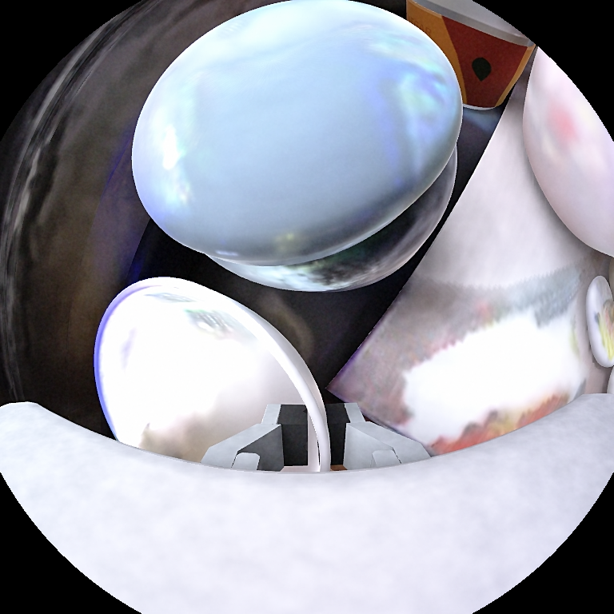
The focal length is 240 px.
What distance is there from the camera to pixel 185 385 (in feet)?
0.413

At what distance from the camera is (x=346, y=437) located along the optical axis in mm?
67

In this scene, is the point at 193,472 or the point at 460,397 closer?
the point at 193,472

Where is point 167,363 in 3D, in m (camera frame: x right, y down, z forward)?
(-0.080, 0.032, 0.119)

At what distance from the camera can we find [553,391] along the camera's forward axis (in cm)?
10.2

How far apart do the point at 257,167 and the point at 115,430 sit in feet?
0.447

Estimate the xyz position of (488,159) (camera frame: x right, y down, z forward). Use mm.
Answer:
(121, -98, 106)

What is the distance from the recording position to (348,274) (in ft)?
0.227

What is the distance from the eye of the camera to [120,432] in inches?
3.44

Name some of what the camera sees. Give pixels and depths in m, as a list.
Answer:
- rounded lid (284, 89): 0.037 m

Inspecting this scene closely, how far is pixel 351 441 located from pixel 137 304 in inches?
3.76

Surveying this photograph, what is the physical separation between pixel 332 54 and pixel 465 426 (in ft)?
0.640

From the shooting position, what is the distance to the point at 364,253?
0.202 ft

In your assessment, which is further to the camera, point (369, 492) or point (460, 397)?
point (460, 397)

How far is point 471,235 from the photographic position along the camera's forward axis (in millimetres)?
116

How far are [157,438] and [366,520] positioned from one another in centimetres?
13.2

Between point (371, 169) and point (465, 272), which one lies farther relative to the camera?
point (465, 272)

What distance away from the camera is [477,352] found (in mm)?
120
